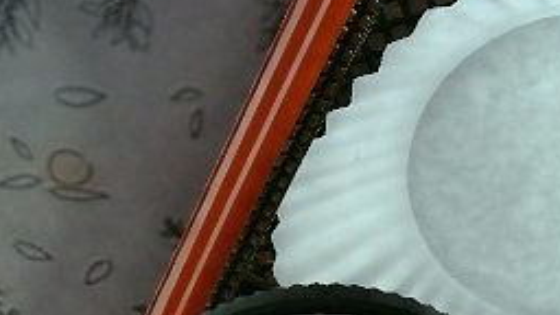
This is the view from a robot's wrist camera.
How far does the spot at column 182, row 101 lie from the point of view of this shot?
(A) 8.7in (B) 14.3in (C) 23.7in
(A)
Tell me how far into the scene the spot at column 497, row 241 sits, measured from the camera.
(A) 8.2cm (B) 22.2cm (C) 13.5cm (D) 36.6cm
(B)
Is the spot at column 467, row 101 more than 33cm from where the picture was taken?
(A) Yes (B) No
(B)
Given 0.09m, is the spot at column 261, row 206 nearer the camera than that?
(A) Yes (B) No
(B)
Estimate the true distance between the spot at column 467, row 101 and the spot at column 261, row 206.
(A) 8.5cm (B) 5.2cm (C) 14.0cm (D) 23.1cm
(B)
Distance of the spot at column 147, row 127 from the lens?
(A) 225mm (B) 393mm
(A)
